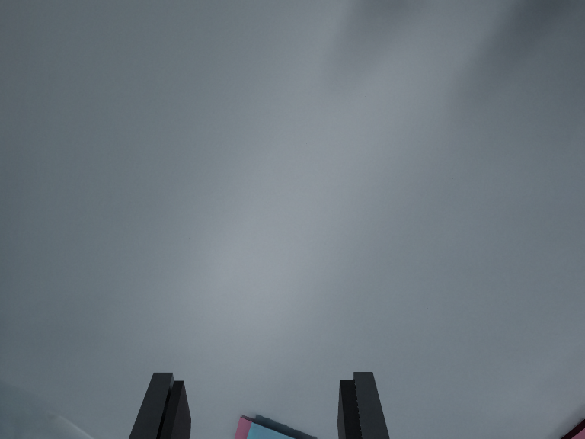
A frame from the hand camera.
In the eye-in-hand camera, how far vertically is the point at (264,432) from the gripper's approach line in mm?
down 141 mm
In the eye-in-hand camera, how far vertically is the point at (254,427) from the gripper's approach line in mm?
down 139 mm
In the eye-in-hand camera, how far vertically is the point at (256,423) from the gripper's approach line in mm?
down 139 mm
